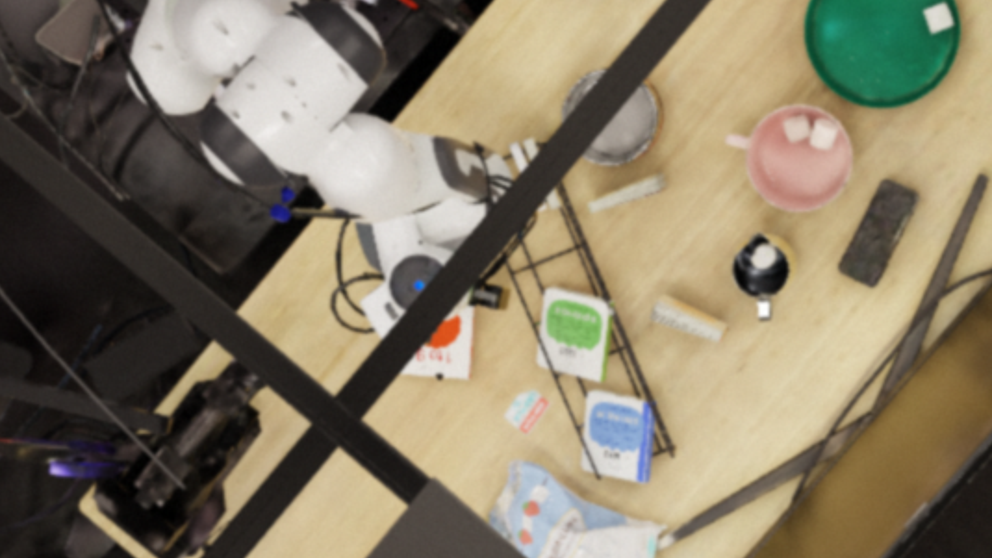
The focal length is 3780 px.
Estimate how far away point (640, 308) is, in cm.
457.3
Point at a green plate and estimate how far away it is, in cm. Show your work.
Pixel: (855, 50)
Edge pixels: (804, 29), (960, 29)
Size in the image = 960 - 804 = 156 px
Real size ~ 18.5 cm
Depth = focal length * real size / size in the image = 3780 * 18.5 / 156 = 448.3 cm
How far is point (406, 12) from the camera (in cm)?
462.3
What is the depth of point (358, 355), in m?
4.611
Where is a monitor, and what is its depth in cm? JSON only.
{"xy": [911, 436], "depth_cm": 428.8}
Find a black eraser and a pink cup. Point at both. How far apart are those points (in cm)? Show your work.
Black eraser: pixel (883, 225), depth ~ 450.9 cm
Pink cup: pixel (768, 165), depth ~ 454.1 cm
Gap across the image ~ 15.3 cm
Depth gap = 454.1 - 450.9 = 3.2 cm
Straight-line distance = sqrt(gap across the image**2 + depth gap**2) = sqrt(15.3**2 + 3.2**2) = 15.6 cm
